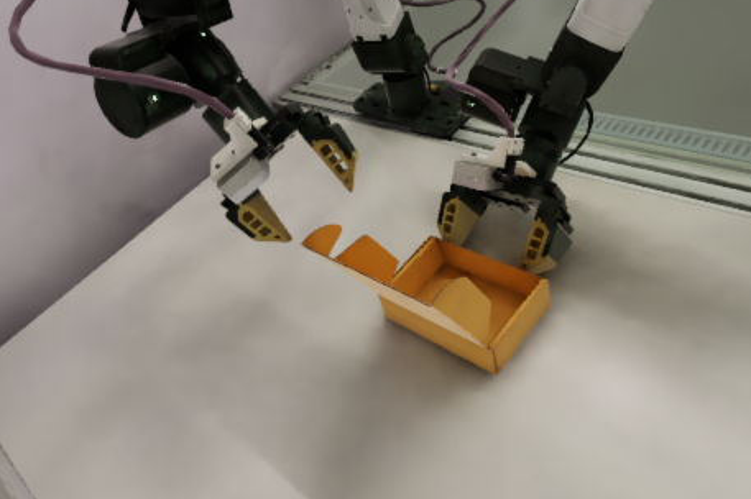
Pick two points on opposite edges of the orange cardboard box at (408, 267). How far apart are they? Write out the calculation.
Actual size ≈ 22.5 cm
Edges: (328, 225), (529, 331)
Apparent size = sqrt((529 - 328)^2 + (331 - 225)^2) = 227 px
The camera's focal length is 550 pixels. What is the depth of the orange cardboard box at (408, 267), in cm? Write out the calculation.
Distance = focal length * actual size / apparent size = 550 * 22.5 / 227 = 54.5 cm
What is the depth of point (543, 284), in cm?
54.1
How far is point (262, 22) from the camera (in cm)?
97.9
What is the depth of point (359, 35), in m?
0.747
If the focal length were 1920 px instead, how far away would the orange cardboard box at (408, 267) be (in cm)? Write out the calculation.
Distance = focal length * actual size / apparent size = 1920 * 22.5 / 227 = 190.3 cm
